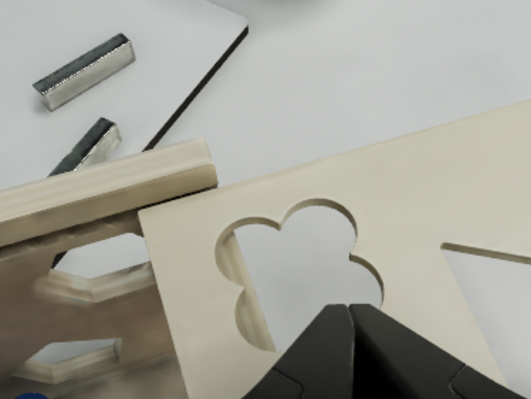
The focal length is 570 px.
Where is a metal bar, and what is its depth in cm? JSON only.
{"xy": [77, 70], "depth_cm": 32.1}
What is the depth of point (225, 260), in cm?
15.6
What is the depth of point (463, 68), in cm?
36.0
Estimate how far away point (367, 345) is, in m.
0.088
